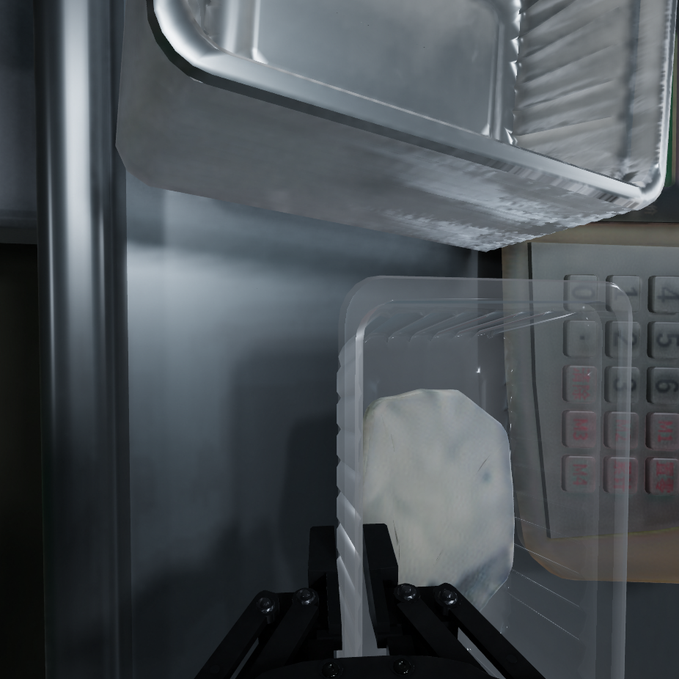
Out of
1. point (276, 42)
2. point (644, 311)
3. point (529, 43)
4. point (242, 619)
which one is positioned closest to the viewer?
point (242, 619)

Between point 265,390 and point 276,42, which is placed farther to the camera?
point 265,390

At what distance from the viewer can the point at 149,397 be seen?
21.8cm

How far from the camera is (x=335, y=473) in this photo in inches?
10.17

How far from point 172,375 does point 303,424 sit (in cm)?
6.2

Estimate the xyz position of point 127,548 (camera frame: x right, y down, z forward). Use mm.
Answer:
(-82, 80, 217)

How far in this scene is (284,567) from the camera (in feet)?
0.82

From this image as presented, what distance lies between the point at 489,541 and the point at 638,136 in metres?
0.16

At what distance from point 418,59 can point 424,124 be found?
3.15 inches

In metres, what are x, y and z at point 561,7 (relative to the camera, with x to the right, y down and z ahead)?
(0.087, -0.131, 0.222)

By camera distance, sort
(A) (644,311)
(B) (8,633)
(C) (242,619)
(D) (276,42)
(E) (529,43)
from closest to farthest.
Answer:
(C) (242,619) → (D) (276,42) → (E) (529,43) → (A) (644,311) → (B) (8,633)

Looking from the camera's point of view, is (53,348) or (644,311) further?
(644,311)

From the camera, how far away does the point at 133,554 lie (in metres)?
0.22

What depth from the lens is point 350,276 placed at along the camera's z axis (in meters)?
0.26

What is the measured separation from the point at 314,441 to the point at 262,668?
13.0 cm

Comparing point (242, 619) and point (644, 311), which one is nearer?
point (242, 619)

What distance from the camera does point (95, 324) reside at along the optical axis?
0.19m

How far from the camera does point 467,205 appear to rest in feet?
0.65

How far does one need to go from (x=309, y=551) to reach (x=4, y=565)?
91.4cm

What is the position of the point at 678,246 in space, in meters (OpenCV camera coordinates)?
(0.159, -0.044, 0.268)

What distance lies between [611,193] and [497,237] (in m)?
0.06

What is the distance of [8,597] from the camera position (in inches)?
34.28

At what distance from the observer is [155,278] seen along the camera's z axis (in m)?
0.22
